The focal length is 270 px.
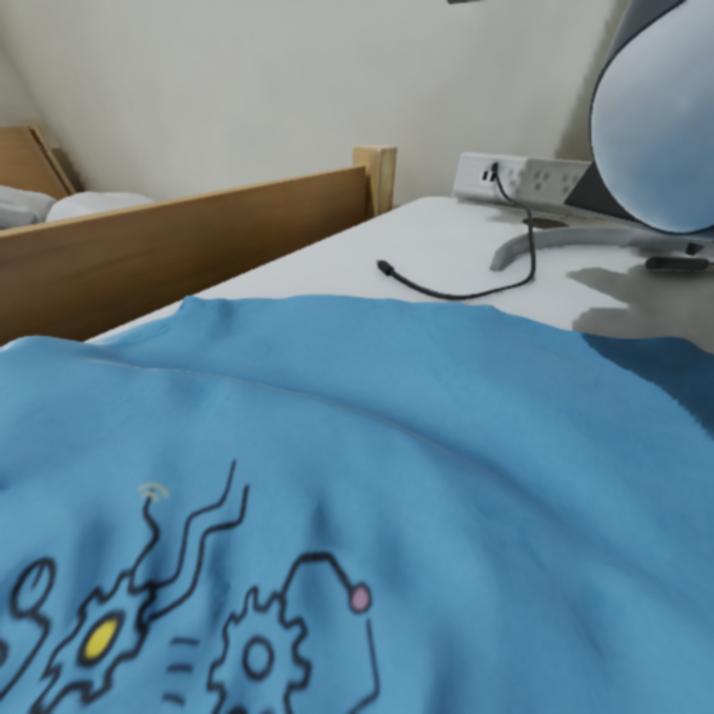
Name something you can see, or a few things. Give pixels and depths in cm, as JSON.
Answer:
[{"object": "black cable", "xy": [381, 265], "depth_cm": 27.2}]

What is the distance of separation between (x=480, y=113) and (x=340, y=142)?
0.997 ft

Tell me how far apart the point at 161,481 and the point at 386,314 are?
15.3 centimetres

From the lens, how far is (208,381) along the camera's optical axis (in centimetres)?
11.7

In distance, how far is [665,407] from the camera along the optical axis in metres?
0.128

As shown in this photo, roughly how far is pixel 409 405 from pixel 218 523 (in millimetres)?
94

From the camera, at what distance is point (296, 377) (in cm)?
15.7

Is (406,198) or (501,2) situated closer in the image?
(501,2)

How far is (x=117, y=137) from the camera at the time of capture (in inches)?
45.61

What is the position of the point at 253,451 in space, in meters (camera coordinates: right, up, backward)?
(-0.037, -0.034, -0.096)

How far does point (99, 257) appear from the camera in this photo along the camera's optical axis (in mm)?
235

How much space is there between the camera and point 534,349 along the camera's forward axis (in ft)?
0.553

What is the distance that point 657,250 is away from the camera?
1.077 ft

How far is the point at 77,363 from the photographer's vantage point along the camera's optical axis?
0.110 meters

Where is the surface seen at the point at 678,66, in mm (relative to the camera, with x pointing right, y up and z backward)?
(85, 77, -71)

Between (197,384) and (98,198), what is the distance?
1.245m

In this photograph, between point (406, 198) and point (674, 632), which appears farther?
point (406, 198)
